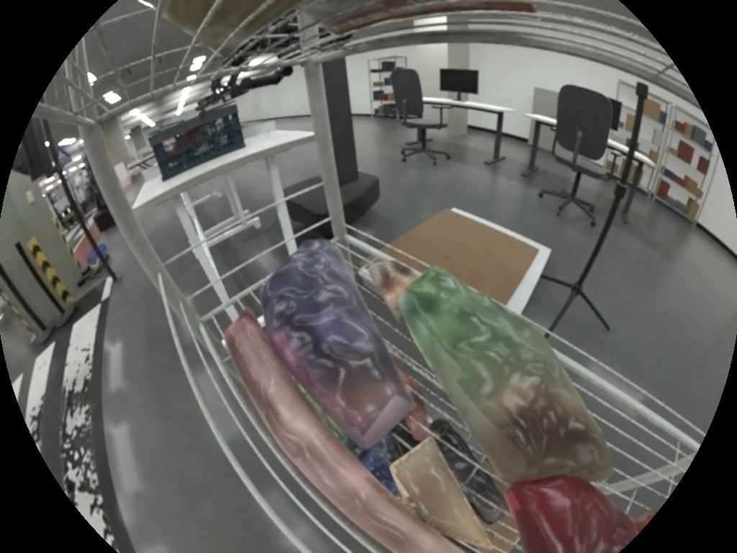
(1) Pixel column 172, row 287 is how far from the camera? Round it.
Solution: roughly 23 cm
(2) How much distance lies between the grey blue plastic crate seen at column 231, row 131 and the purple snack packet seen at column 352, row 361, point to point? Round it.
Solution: roughly 82 cm
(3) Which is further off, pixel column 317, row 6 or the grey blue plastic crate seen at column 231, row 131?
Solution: the grey blue plastic crate seen at column 231, row 131
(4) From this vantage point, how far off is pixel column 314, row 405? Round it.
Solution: roughly 40 cm
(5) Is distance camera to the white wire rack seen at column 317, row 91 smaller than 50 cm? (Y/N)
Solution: Y
